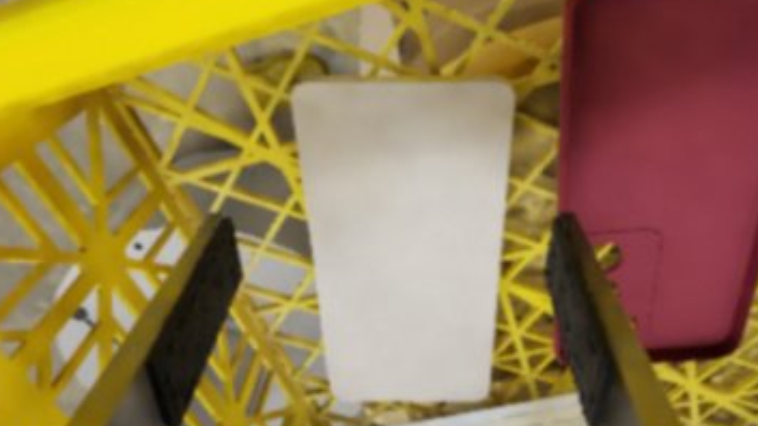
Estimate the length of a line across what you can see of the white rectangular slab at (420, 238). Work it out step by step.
Physical size ≈ 7.2 cm
Edge pixels: (310, 238), (501, 238)
Size in pixels = 501 - 310 = 191 px
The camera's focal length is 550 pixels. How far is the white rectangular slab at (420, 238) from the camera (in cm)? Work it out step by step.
Depth = focal length * physical size / size in pixels = 550 * 7.2 / 191 = 20.7 cm
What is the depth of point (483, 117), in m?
0.181
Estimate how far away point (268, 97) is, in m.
0.891
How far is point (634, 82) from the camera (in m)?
0.180
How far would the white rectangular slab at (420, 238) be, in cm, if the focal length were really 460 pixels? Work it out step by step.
Depth = focal length * physical size / size in pixels = 460 * 7.2 / 191 = 17.3 cm
